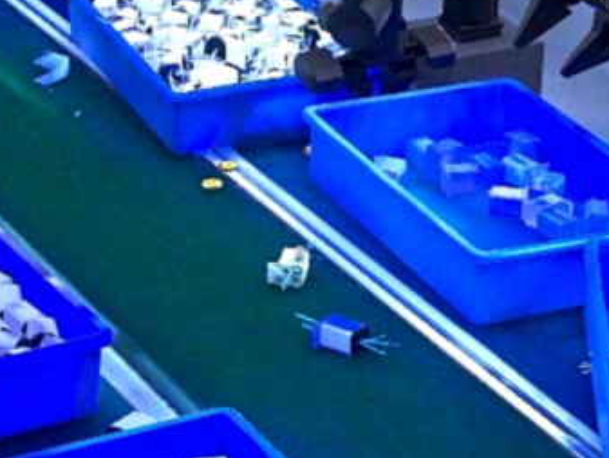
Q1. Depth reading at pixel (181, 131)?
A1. 10.5 ft

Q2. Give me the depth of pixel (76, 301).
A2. 8.7 ft

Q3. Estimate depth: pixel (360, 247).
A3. 9.8 ft

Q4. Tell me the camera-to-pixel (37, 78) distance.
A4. 11.2 ft

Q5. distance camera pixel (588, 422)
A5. 8.7 ft

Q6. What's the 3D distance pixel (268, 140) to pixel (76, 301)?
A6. 2.1 ft

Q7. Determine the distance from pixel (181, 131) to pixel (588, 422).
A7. 2.4 ft

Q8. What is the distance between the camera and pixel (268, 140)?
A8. 10.6 ft

